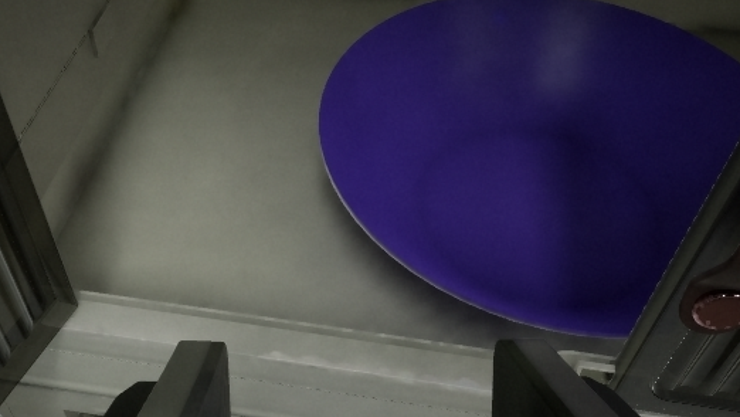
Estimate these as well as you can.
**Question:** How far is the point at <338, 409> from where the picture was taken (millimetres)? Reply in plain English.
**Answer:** Around 279 mm.

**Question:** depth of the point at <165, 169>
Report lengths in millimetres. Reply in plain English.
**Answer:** I'd estimate 368 mm.

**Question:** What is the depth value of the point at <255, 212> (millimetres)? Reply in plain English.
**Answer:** The camera is 353 mm from the point at <255, 212>.

